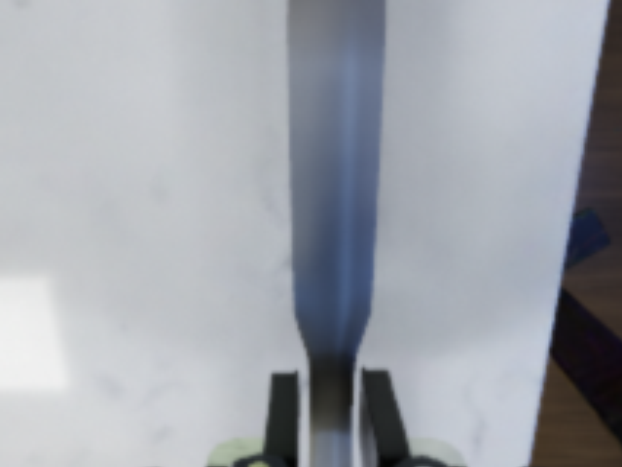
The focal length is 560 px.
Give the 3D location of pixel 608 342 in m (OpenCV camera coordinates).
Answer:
(0.375, 0.141, 0.692)

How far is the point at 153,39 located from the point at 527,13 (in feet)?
0.300

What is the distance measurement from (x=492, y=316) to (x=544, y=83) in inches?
2.55

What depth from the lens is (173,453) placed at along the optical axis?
0.178 meters

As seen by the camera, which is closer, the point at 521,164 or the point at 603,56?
the point at 521,164

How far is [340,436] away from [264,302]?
0.146ft

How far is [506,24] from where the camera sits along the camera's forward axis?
143 mm

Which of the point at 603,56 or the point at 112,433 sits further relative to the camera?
the point at 603,56

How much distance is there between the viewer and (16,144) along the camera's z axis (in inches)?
5.96

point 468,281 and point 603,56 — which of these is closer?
point 468,281

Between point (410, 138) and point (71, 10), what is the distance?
0.090m

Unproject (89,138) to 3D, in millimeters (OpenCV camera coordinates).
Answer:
(-59, -24, 151)

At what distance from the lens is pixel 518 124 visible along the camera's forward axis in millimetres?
149

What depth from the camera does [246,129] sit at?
0.150m

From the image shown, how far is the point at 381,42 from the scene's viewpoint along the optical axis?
121 mm

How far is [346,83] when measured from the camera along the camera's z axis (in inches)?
4.79

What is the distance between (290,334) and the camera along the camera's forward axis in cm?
16.6
